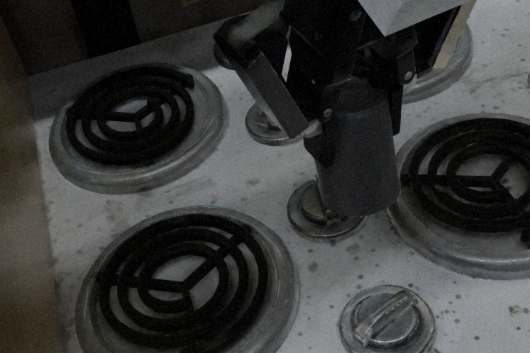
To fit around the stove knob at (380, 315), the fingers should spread 3.5 centimetres.
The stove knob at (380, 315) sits 43.4 centimetres from the camera.
